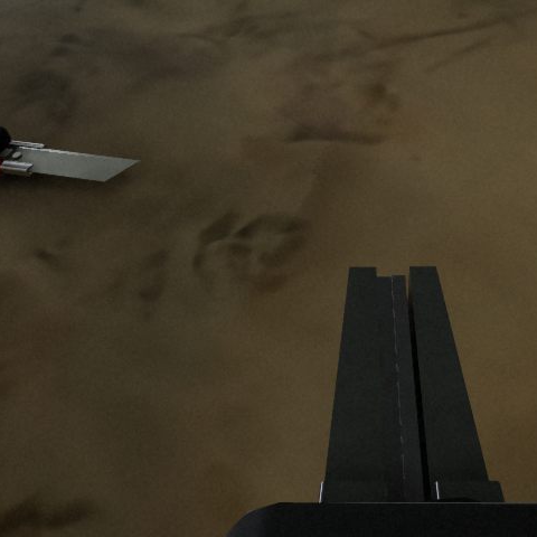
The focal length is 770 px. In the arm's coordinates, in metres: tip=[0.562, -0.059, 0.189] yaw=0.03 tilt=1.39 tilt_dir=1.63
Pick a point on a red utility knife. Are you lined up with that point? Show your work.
Red utility knife: pixel (37, 162)
Where the gripper would land, going straight down: below the image
Error right in the image ≈ -0.191 m
Error up in the image ≈ 0.231 m
Image right, in the arm's axes = (cos(yaw), sin(yaw)) = (cos(0.03), sin(0.03)) = (1.000, 0.030)
Image up, in the arm's axes = (-sin(yaw), cos(yaw)) = (-0.030, 1.000)
Move = error right × image right + error up × image up = -0.191 × (1.000, 0.030) + 0.231 × (-0.030, 1.000) = (-0.198, 0.225) m
Goal = tip + move = (0.562, -0.059) + (-0.198, 0.225) = (0.364, 0.166) m
Length of the move = √((-0.198)² + 0.225²) = 0.300 m
Lined up (within 0.02 m)? 0.300 ≥ 0.02, so no
